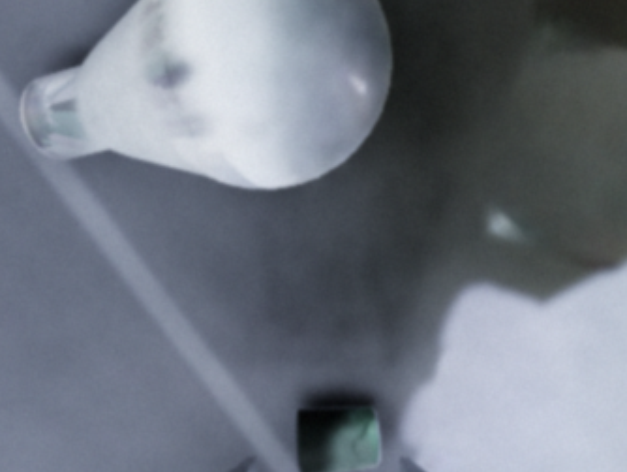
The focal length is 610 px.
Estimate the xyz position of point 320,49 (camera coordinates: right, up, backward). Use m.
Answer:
(0.001, 0.035, -0.109)

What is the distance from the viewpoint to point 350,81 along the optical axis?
11.5 centimetres

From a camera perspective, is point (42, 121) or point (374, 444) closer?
point (42, 121)

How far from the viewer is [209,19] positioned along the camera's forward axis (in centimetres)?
10.7

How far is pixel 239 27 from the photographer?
106mm

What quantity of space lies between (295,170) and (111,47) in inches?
1.88

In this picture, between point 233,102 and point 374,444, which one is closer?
point 233,102

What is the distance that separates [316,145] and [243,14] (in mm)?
29

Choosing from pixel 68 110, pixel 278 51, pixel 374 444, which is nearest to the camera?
pixel 278 51

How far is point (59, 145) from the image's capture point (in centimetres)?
15.1

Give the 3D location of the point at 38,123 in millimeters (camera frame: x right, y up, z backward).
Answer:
(-67, 28, -148)

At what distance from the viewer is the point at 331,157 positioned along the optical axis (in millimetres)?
126

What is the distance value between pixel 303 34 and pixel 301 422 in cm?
12.2

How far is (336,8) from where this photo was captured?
0.364 feet

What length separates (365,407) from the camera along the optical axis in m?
0.197

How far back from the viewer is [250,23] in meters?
0.106
